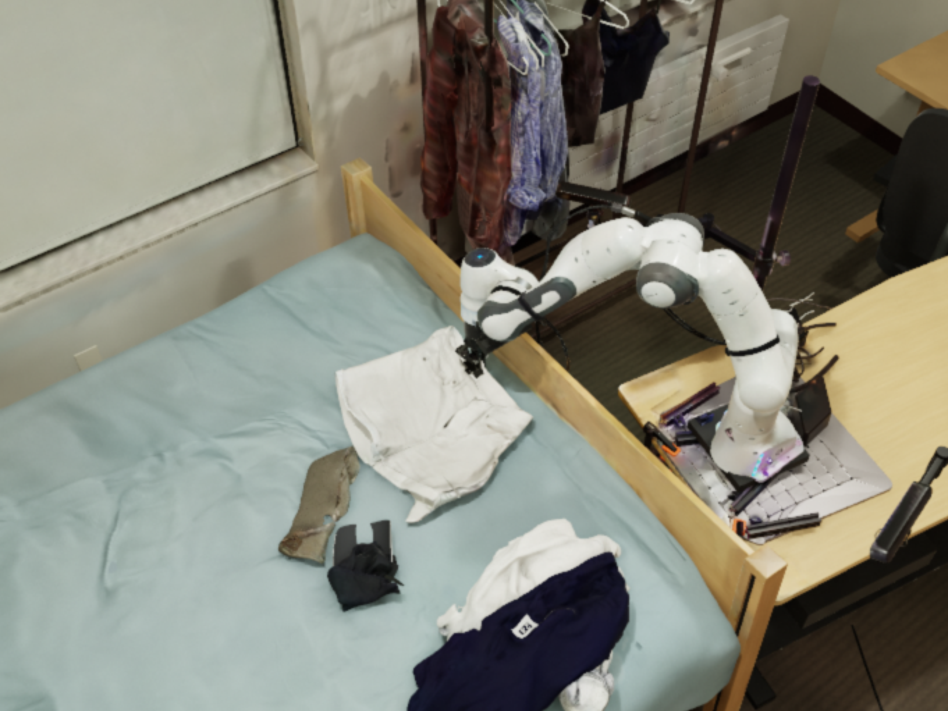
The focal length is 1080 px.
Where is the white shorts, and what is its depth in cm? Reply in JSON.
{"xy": [429, 397], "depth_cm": 262.6}
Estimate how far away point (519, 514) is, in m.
2.443
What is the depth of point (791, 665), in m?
3.118
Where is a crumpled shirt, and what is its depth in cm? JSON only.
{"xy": [586, 707], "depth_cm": 209.5}
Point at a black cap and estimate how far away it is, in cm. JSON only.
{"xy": [354, 582], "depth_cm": 225.4}
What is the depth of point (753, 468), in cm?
248.7
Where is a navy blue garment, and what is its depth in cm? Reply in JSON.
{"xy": [568, 633], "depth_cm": 211.8}
